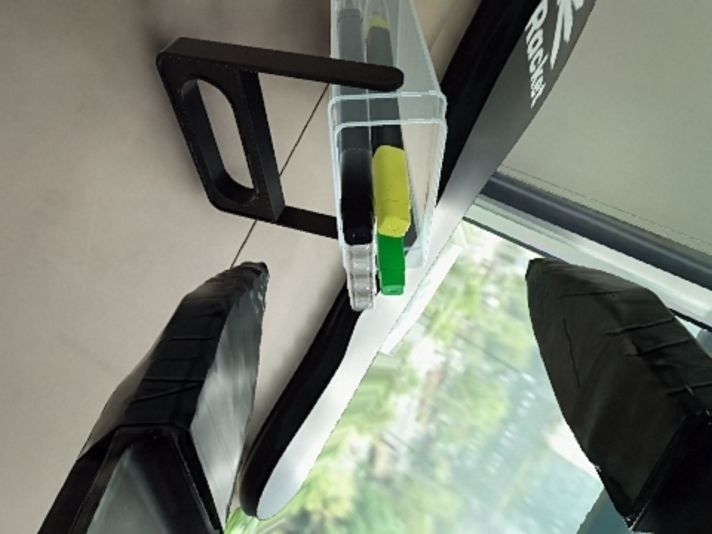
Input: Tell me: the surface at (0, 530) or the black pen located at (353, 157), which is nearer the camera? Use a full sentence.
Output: Of the surface at (0, 530) and the black pen located at (353, 157), the shallower in depth is the black pen located at (353, 157).
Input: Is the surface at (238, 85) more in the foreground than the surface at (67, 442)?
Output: yes
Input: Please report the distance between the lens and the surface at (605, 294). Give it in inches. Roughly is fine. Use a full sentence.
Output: The scene depth at the surface at (605, 294) is 3 inches.
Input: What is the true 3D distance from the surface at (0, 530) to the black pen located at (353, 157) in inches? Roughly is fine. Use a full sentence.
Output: A string stretched from the surface at (0, 530) to the black pen located at (353, 157) would measure 10 inches.
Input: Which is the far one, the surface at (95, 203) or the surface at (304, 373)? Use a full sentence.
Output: Comparing the surface at (95, 203) with the surface at (304, 373), the object at greater depth is the surface at (304, 373).
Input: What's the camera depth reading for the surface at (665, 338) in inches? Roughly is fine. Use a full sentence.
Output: The surface at (665, 338) sits 3 inches from the camera.
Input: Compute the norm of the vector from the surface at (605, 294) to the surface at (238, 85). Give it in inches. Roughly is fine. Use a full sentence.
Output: The distance of the surface at (605, 294) from the surface at (238, 85) is about 6 inches.
